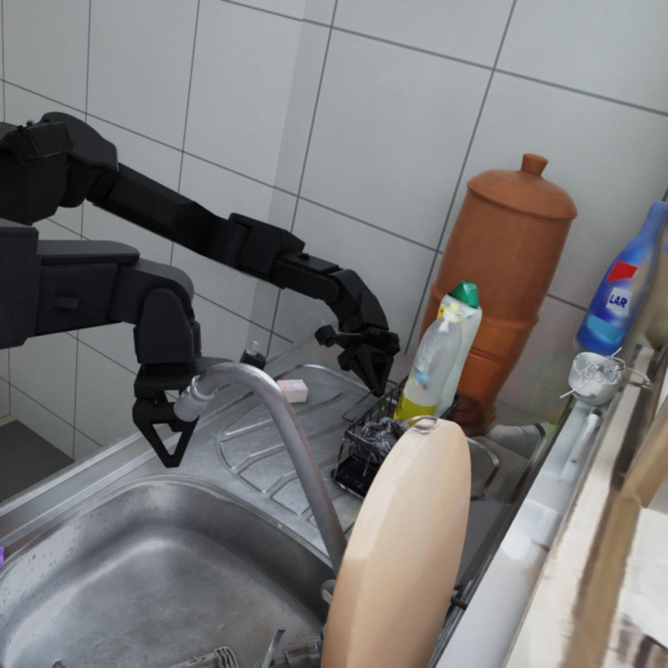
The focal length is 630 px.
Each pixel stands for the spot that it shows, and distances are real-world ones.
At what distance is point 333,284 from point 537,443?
1.529 feet

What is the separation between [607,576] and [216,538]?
0.562m

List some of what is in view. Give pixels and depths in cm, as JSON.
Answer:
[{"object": "round wooden cutting board", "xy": [400, 575], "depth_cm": 41.6}, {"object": "white brush", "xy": [596, 417], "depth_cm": 75.5}, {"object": "white dish", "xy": [584, 378], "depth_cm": 78.8}, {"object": "blue cleaner bottle", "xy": [595, 335], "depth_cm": 91.0}, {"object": "clear detergent bottle", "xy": [423, 378], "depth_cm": 92.3}, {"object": "black wire caddy", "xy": [346, 475], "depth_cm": 94.3}]

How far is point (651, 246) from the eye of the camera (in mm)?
857

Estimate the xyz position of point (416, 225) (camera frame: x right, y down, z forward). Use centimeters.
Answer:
(16.2, -21.3, 123.3)

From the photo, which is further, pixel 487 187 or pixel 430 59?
pixel 430 59

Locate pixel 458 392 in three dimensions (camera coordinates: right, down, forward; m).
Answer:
(0.213, 0.100, 1.074)

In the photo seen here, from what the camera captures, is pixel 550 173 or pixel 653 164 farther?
pixel 550 173

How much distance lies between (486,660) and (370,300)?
29.47 inches

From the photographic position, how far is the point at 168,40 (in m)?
1.410

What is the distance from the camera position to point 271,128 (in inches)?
52.71

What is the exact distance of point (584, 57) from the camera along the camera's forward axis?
1.001 meters

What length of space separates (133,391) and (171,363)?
4.115 feet

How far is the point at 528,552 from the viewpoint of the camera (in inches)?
21.32

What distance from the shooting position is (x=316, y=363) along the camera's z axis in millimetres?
1220

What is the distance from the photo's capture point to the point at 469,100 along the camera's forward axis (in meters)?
1.112

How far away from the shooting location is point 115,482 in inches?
32.74

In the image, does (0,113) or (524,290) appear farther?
(0,113)
